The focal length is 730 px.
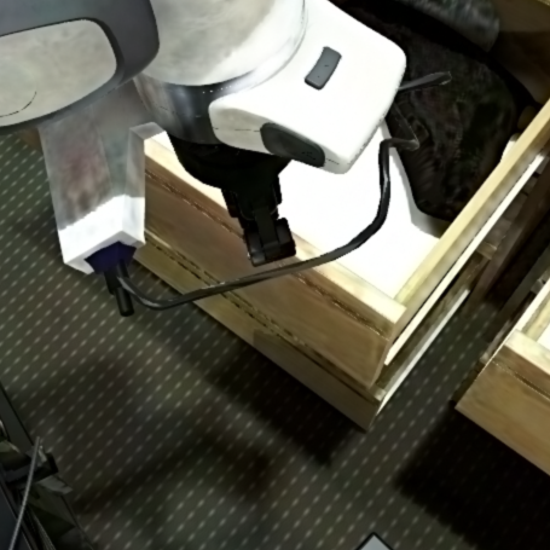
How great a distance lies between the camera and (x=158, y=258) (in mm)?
1330

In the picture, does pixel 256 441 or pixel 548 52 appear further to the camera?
pixel 256 441

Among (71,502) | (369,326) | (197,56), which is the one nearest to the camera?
(197,56)

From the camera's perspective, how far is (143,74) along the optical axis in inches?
12.86

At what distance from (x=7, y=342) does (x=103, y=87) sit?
124.9 cm

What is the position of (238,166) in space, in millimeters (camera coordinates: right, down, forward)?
(-20, -57, 391)

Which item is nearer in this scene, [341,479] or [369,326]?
[369,326]

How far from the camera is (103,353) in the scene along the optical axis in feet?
4.628

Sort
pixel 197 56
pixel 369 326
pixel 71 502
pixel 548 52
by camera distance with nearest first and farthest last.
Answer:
pixel 197 56, pixel 369 326, pixel 548 52, pixel 71 502

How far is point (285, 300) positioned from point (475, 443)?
0.707 meters

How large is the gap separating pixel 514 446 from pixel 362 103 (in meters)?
0.560

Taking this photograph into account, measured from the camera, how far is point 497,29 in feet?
2.960

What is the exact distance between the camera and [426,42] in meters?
0.880

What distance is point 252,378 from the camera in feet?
4.548

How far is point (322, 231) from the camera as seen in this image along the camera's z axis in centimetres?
88.4

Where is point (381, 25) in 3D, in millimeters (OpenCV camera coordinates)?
(127, -298, 907)

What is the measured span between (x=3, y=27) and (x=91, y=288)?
4.163 ft

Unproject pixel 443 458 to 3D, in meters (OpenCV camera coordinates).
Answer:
(0.299, 0.330, 1.319)

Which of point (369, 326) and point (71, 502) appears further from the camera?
point (71, 502)

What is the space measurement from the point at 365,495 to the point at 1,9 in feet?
3.878

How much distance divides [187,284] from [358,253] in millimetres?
537

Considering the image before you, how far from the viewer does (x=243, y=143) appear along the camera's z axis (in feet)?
1.150

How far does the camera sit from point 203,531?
4.150 ft
